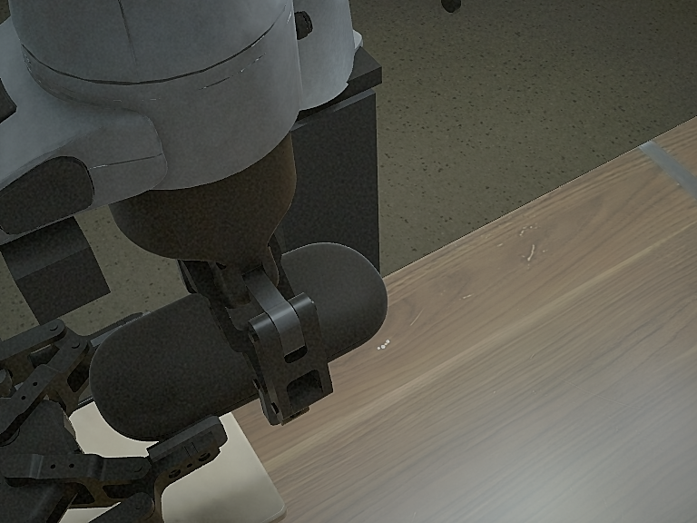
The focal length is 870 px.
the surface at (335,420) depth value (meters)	0.74
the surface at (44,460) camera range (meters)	0.41
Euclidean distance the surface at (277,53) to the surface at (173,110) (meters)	0.04
